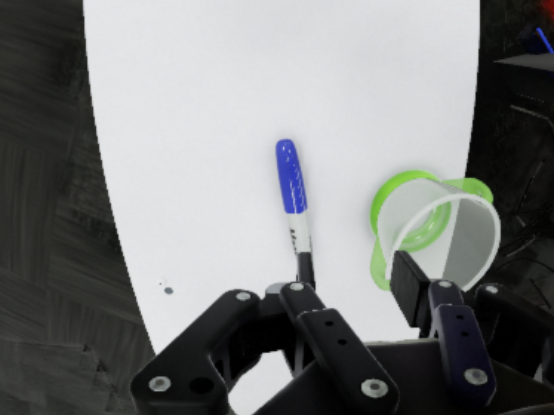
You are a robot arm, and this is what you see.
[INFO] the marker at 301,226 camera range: 26 cm
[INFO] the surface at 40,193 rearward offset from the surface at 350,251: 61 cm
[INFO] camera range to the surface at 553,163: 101 cm
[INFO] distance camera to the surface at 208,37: 21 cm
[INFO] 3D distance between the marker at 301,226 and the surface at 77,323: 124 cm
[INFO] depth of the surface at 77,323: 113 cm
